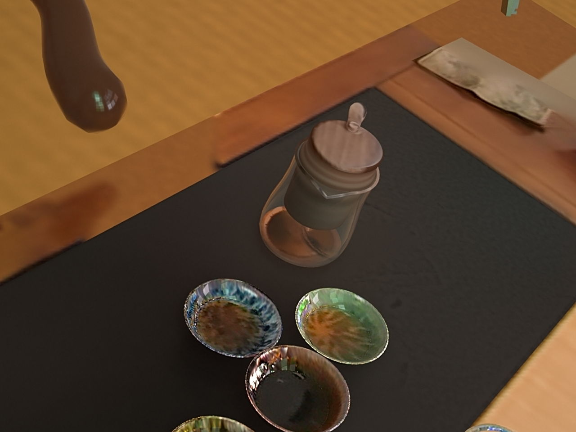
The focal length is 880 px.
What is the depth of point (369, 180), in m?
0.788
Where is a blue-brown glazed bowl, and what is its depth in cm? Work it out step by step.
Pixel: (243, 325)
Edges: (184, 302), (281, 335)
Apparent size = √((281 - 184)² + (335 - 302)²) = 102 px
True size ≈ 8.5 cm
Distance = focal length · true size / apparent size = 880 · 8.5 / 102 = 73.3 cm
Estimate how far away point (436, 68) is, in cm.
118.5
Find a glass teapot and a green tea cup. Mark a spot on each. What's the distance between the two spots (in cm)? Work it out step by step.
Glass teapot: at (323, 225), depth ≈ 80.2 cm
Green tea cup: at (323, 326), depth ≈ 77.6 cm
Offset across the image ≈ 8.9 cm
Depth offset = 80.2 - 77.6 = 2.6 cm
Distance = √(offset across the image² + depth offset²) = √(8.9² + 2.6²) = 9.3 cm
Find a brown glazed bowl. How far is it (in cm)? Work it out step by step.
Pixel: (300, 372)
Edges: (246, 388), (348, 388)
Apparent size = 348 - 246 = 102 px
True size ≈ 8.3 cm
Distance = focal length · true size / apparent size = 880 · 8.3 / 102 = 71.6 cm
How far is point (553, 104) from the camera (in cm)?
119.5
